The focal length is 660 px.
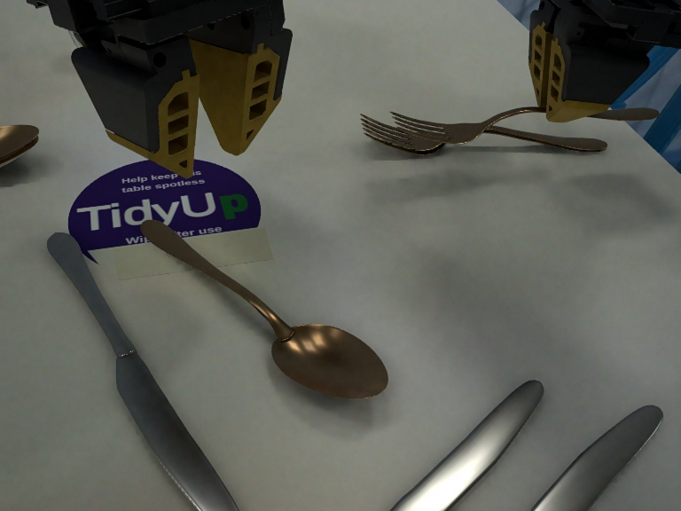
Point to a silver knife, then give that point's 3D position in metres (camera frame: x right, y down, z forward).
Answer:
[496,426], at (0.078, 0.085, 0.331)

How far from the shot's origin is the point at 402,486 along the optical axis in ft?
1.008

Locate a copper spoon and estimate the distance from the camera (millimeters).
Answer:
[306, 360], 355 millimeters

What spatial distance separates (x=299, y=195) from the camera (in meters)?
0.463

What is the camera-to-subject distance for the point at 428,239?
43.9 cm

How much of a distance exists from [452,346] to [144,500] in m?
0.179

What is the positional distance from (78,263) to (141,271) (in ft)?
0.118

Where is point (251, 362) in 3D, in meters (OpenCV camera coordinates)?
(-0.048, 0.057, 0.354)

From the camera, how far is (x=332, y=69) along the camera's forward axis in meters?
0.605

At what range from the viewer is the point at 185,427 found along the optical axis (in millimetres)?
322

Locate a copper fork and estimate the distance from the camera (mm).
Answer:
[476,129], 468 mm

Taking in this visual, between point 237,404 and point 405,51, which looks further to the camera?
point 405,51

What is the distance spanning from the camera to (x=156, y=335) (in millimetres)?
362

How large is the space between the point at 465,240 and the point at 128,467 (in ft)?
0.822

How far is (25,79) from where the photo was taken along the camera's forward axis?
21.72 inches

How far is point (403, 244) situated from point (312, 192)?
0.079 metres

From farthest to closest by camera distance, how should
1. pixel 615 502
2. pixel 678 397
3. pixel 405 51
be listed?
1. pixel 405 51
2. pixel 678 397
3. pixel 615 502

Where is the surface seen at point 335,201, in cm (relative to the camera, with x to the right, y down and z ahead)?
(-0.3, -3.7, 46.1)

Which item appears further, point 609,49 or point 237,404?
point 609,49

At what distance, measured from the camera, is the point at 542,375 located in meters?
0.362
